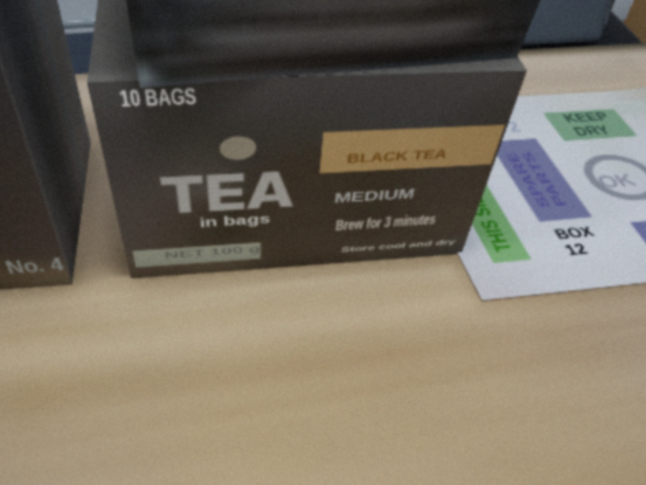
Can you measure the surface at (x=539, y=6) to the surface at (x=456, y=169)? 860 millimetres
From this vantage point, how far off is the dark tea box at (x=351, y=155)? Around 238 millimetres.
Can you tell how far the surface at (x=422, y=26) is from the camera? About 209 millimetres from the camera.
